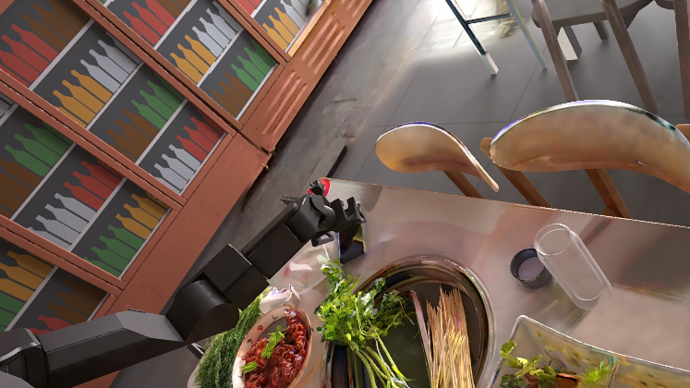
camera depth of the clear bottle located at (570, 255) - 67.7 cm
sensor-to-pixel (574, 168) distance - 106.6 cm
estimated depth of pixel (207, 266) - 99.8 cm
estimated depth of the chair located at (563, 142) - 101.5 cm
